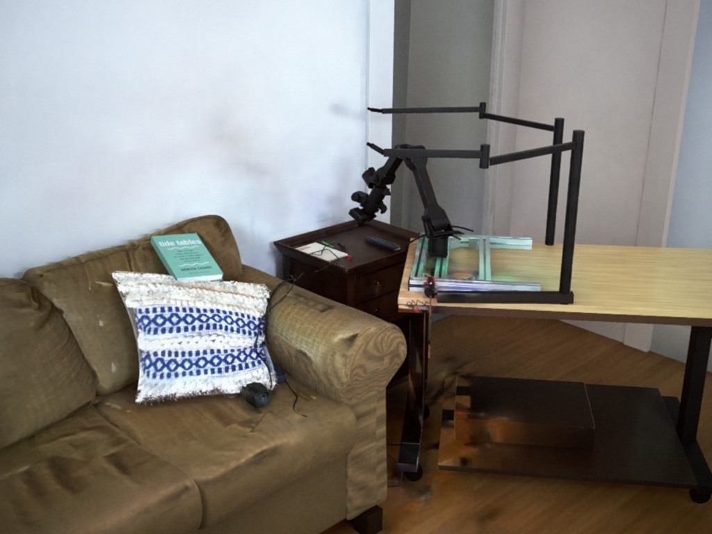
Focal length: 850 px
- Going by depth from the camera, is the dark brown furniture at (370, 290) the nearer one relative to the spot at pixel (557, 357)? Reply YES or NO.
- YES.
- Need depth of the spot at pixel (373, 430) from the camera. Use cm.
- Approximately 263 cm.
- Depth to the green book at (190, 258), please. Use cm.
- Approximately 271 cm.
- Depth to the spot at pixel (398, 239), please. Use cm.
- Approximately 345 cm.
